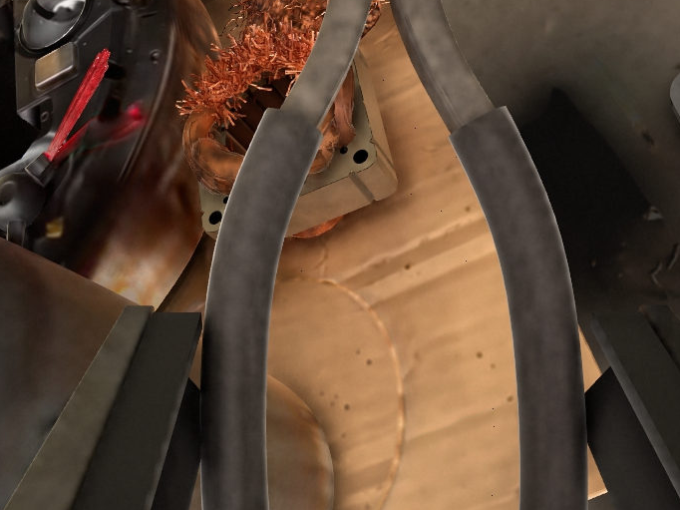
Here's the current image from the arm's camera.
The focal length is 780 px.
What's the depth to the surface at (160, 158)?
31.9 cm.
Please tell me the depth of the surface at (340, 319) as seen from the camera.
30.8 cm.
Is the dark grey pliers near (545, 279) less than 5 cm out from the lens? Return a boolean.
False
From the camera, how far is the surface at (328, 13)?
12.4 cm.
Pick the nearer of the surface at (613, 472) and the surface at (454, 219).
The surface at (613, 472).
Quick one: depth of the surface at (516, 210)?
12.2 cm.
